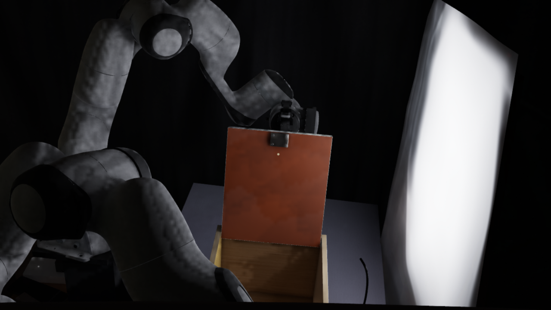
- What's the z-distance of the spot at pixel (231,187) from the camera? Roughly is fine. Write numbers in words.
- One hundred thirty-five centimetres.
- How far does the camera sit from the spot at pixel (545,213)? Roughly is fine. Write numbers in words.
- One hundred thirty-five centimetres.
- i need the depth for the spot at pixel (548,286)
Roughly is fine. Write numbers in words.
- One hundred twenty-seven centimetres.
- Check which of the spot at pixel (343,264) and the spot at pixel (193,274) is farther from the camera.
- The spot at pixel (343,264).
